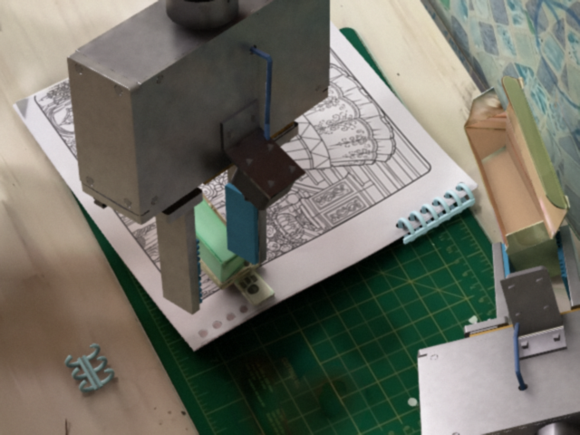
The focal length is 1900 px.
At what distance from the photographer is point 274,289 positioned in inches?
45.18

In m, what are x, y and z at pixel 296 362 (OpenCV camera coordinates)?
(0.004, 0.087, 1.137)

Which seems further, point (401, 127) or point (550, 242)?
point (401, 127)

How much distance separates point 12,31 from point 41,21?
0.067ft

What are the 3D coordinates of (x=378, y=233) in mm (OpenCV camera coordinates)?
(55, 10, 1178)

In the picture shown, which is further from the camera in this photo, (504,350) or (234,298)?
(234,298)

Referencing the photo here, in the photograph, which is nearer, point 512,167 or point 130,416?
point 130,416

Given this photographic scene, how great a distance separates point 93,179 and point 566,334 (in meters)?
0.286

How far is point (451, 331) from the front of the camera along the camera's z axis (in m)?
1.154

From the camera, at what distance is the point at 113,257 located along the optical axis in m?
1.166

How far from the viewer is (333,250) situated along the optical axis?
3.836ft

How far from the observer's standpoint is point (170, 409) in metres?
1.121

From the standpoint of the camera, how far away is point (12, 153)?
1.204m

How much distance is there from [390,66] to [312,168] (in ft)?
0.328

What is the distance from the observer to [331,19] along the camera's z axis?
127.2cm

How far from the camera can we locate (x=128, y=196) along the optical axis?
93.3 cm

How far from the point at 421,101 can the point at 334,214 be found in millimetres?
110
